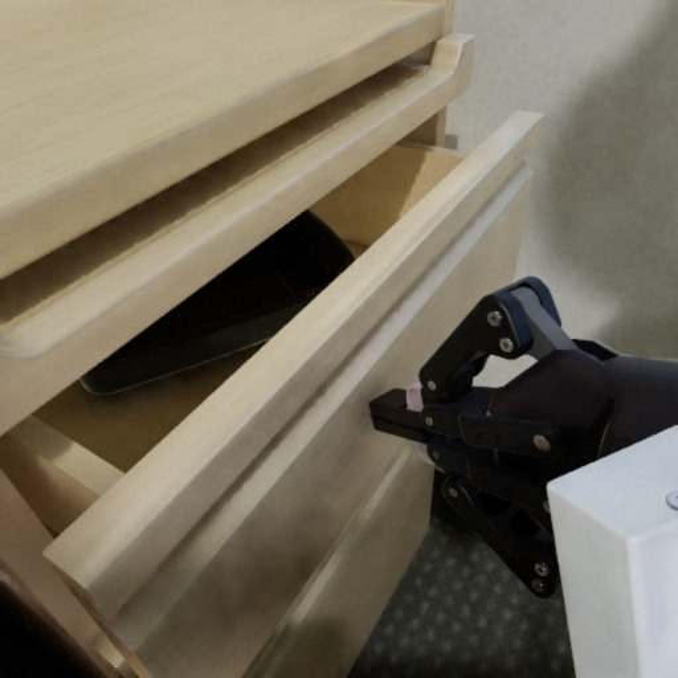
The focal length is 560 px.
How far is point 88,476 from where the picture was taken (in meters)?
0.202

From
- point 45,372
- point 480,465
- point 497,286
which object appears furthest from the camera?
point 497,286

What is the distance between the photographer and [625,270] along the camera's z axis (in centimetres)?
50.3

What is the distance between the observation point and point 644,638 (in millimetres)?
77

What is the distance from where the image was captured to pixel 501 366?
655 mm

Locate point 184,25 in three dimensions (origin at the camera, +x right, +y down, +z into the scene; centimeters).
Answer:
(-9.9, -20.1, 35.7)

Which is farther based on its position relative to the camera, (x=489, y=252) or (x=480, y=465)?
(x=489, y=252)

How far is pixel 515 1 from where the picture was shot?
0.435m

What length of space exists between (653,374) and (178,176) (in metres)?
0.183

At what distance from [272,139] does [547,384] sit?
0.201 meters

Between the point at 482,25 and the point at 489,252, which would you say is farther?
the point at 482,25

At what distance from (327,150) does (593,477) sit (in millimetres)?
228

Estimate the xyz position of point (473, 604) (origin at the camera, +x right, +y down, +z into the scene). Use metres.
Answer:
(0.192, 0.380, 0.794)

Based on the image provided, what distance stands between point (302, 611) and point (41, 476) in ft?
0.973

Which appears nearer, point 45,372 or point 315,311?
point 45,372

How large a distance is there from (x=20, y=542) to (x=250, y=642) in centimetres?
10.6

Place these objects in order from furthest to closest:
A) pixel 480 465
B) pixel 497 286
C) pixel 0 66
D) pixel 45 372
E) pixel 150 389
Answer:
1. pixel 497 286
2. pixel 150 389
3. pixel 0 66
4. pixel 480 465
5. pixel 45 372

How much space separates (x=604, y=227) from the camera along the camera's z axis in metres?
0.492

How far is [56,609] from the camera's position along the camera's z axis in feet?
0.792

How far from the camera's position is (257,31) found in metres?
0.334

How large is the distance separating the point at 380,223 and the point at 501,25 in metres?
0.184

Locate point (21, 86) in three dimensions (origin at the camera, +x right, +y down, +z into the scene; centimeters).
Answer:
(-15.4, -12.3, 27.0)

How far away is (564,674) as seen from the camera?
0.720 meters
